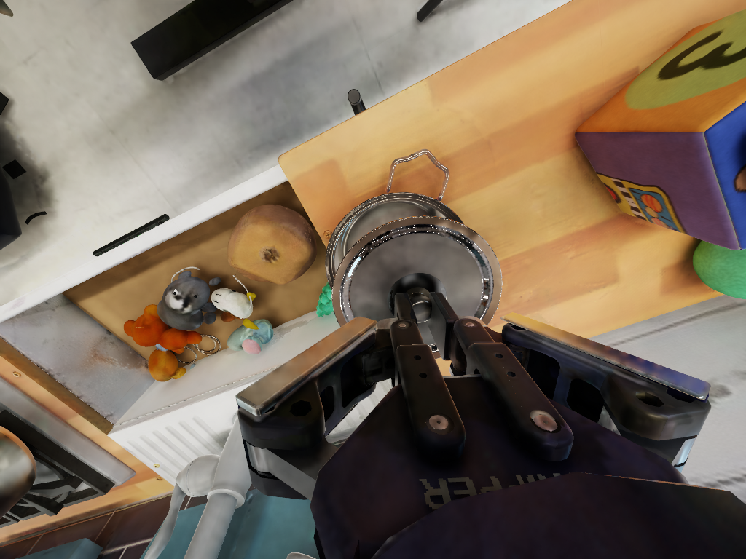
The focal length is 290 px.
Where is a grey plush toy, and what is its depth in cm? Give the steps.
Position in the image: (178, 306)
Opposite edges: (173, 275), (194, 328)
Size in the image = sqrt((194 - 173)^2 + (328 - 275)^2) = 57 px
Actual size ≈ 6.4 cm
Depth = focal length * actual size / size in the image = 290 * 6.4 / 57 = 32.6 cm
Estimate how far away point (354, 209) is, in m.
0.181
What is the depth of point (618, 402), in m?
0.084
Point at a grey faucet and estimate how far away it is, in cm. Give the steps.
Position in the image: (212, 536)
Opposite edges: (198, 523), (225, 534)
Size in the image = sqrt((225 - 198)^2 + (534 - 523)^2) = 29 px
Actual size ≈ 2.2 cm
Depth = focal length * actual size / size in the image = 290 * 2.2 / 29 = 22.0 cm
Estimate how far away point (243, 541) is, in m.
0.242
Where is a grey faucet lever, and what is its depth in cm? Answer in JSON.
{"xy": [202, 478], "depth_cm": 26.3}
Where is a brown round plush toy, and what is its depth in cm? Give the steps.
Position in the image: (280, 260)
Opposite edges: (233, 229), (314, 260)
Size in the image = sqrt((314 - 233)^2 + (260 - 229)^2) = 87 px
Actual size ≈ 7.4 cm
Depth = focal length * actual size / size in the image = 290 * 7.4 / 87 = 24.7 cm
